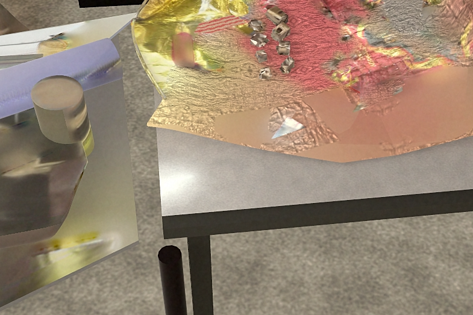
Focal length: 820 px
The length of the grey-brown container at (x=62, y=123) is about 0.12 m.
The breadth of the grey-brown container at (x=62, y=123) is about 0.09 m.
